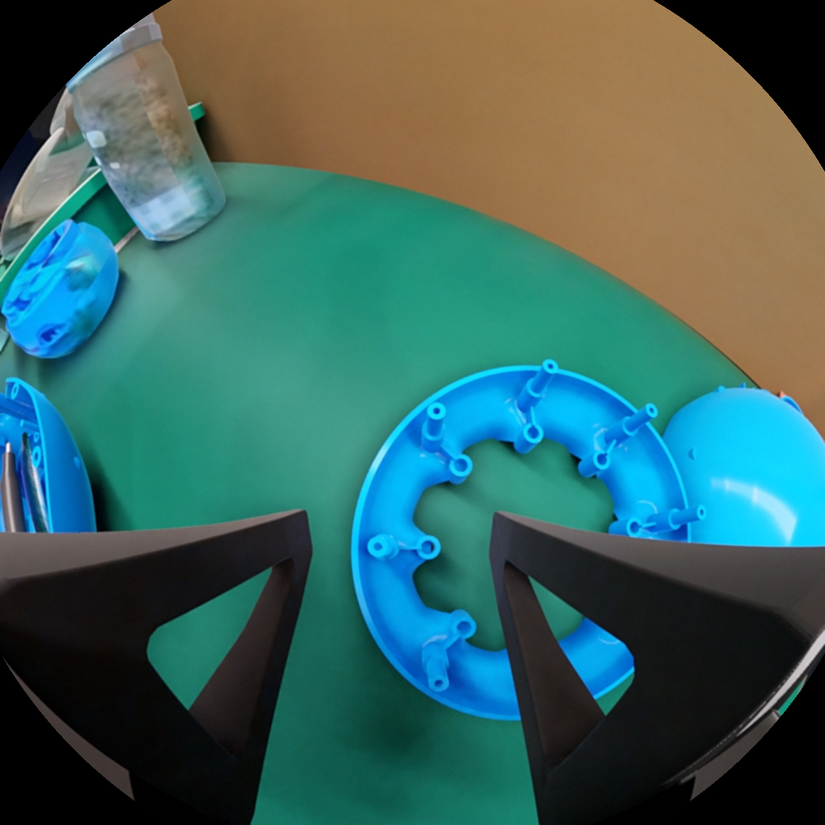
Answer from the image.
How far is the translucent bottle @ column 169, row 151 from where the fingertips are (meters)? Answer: Approximately 0.262 meters.
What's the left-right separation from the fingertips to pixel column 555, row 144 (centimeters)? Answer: 7.6 centimeters right.
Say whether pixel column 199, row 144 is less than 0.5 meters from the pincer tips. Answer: Yes.
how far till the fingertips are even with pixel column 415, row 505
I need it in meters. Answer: Approximately 0.028 meters.
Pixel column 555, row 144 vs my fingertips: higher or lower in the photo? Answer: Higher.
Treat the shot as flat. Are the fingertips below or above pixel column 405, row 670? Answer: Above.
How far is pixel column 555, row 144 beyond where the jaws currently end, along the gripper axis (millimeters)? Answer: Approximately 67 millimeters.
